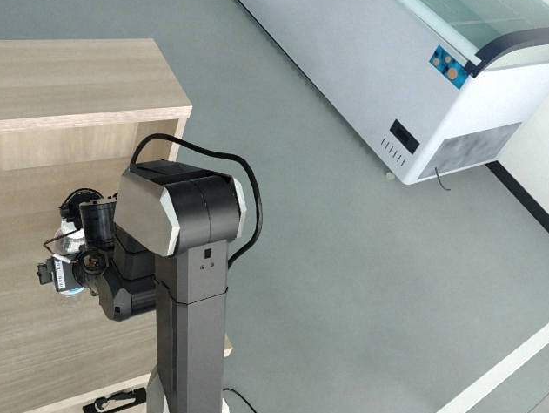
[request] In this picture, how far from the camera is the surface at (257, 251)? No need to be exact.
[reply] 2.2 m.
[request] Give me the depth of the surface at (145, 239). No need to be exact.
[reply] 0.5 m.
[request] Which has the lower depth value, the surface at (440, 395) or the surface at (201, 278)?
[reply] The surface at (201, 278).
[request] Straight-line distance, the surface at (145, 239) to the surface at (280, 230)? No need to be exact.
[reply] 1.8 m.
